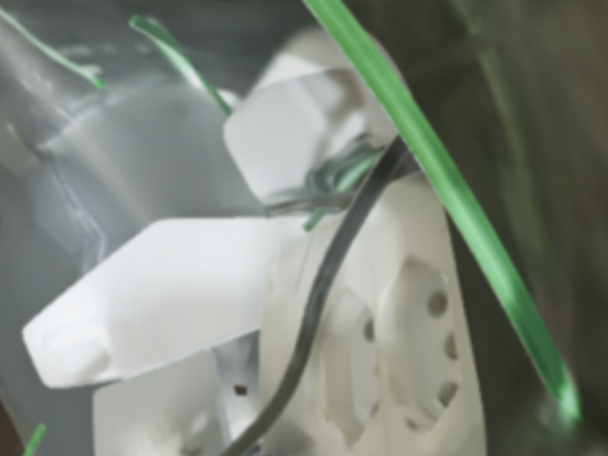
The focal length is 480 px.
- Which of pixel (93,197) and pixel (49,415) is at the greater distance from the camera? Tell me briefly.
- The more distant is pixel (93,197).
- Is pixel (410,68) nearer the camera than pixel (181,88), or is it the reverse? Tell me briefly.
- Pixel (410,68) sits closer.
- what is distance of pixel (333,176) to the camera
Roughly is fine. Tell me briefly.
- I'd estimate 5 inches.
